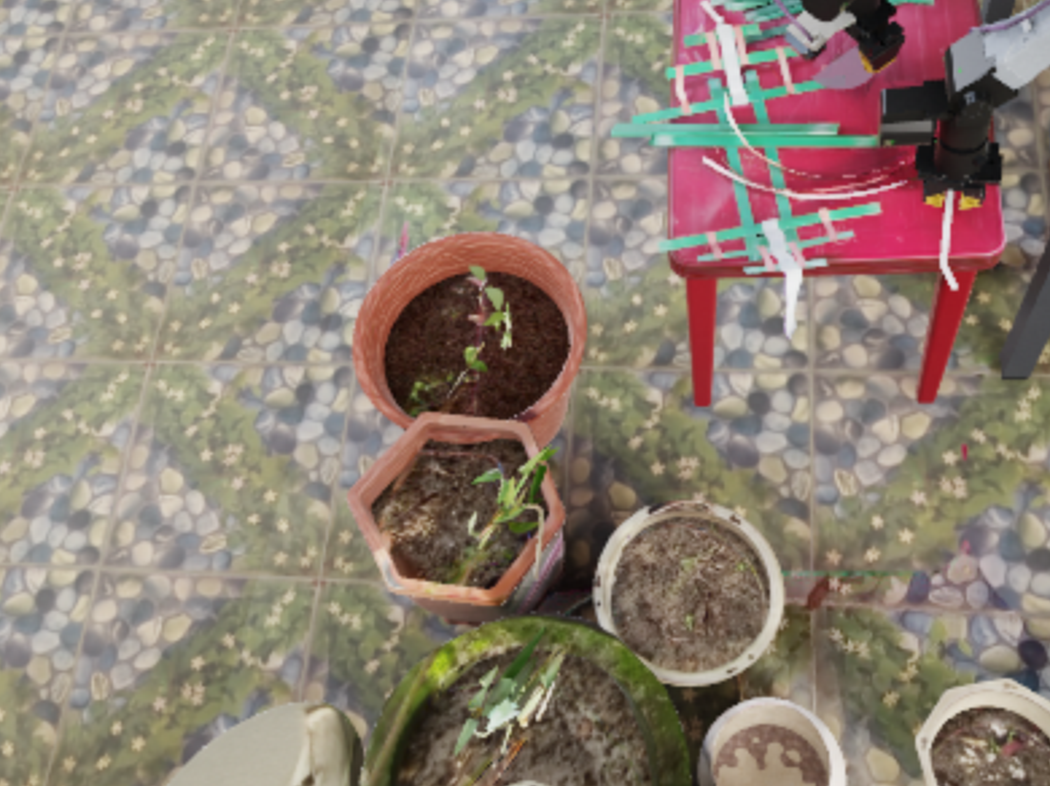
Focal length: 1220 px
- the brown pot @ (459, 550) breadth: 0.30 m.
